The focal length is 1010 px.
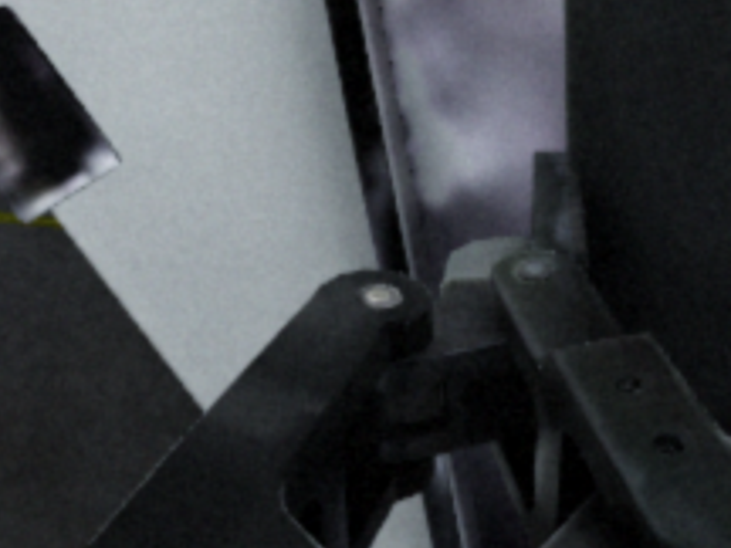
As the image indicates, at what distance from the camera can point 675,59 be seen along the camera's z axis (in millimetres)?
137

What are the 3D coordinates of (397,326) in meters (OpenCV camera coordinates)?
(0.004, 0.006, 0.116)

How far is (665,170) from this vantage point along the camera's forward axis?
14.2cm

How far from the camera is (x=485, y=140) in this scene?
24.8 cm

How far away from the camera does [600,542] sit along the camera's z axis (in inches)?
3.47

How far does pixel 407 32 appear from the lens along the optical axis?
0.242 meters

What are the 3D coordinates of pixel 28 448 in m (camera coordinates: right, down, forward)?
(-0.312, 0.164, 1.076)

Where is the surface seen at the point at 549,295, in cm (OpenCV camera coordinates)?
(2.2, 0.3, 11.8)

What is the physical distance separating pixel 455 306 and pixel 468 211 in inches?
4.96

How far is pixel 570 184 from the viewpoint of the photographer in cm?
14.9

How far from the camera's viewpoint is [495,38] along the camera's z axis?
0.243m

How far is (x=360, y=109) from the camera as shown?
22.1cm

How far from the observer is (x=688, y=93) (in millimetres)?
138
